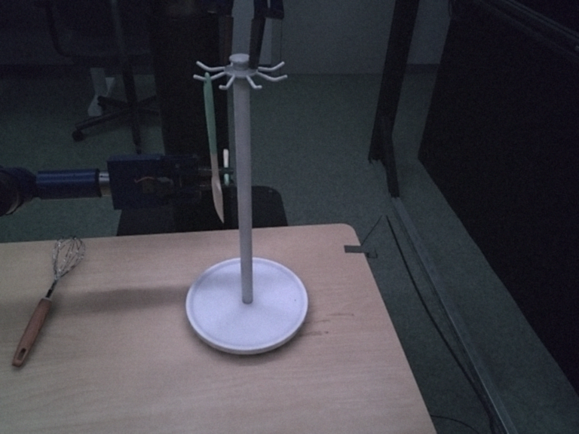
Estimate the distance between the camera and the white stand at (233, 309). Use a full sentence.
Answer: The camera sees the white stand at (233, 309) at a depth of 78cm.
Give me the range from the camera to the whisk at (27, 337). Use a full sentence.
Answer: Measured from the camera, the whisk at (27, 337) is 72cm away.
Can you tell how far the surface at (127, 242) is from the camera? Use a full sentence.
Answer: Along the camera's viewing axis, the surface at (127, 242) is 93cm out.
